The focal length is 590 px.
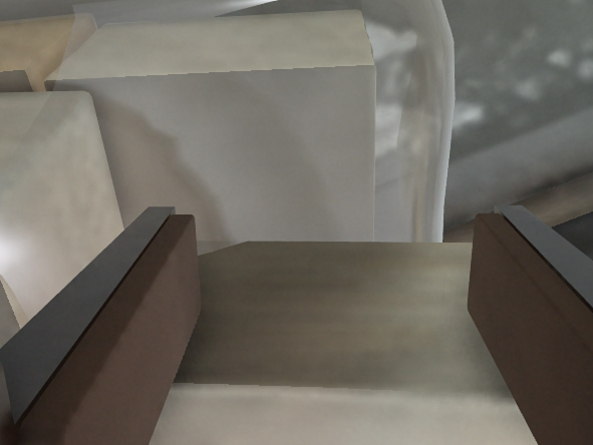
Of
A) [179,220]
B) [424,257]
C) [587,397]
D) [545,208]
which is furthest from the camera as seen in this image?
[545,208]

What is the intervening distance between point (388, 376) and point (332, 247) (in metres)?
0.03

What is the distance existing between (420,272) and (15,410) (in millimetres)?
73

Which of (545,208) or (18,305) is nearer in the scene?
(18,305)

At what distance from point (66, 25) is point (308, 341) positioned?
0.11m

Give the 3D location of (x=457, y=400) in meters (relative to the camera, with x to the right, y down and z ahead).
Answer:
(0.022, 0.024, 0.081)

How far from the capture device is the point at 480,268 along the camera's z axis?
79mm

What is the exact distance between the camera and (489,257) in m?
0.07

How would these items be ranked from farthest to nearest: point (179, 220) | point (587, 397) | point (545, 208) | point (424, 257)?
1. point (545, 208)
2. point (424, 257)
3. point (179, 220)
4. point (587, 397)

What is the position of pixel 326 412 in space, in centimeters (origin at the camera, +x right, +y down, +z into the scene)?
(0.4, 2.7, 8.4)

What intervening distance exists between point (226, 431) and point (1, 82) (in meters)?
0.09

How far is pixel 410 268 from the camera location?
0.336 feet

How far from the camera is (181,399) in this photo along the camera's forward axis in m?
0.08

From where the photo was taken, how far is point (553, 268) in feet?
0.20

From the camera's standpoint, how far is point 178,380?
0.270 ft

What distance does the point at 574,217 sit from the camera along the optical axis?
0.18 m

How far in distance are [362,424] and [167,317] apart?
35mm

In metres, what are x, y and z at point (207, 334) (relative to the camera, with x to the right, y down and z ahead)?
(-0.013, 0.017, 0.090)

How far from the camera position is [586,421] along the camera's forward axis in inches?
1.90

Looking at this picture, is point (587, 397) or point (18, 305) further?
point (18, 305)

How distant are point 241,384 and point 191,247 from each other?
0.02m

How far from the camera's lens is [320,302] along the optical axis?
95 mm

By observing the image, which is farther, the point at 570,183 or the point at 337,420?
the point at 570,183
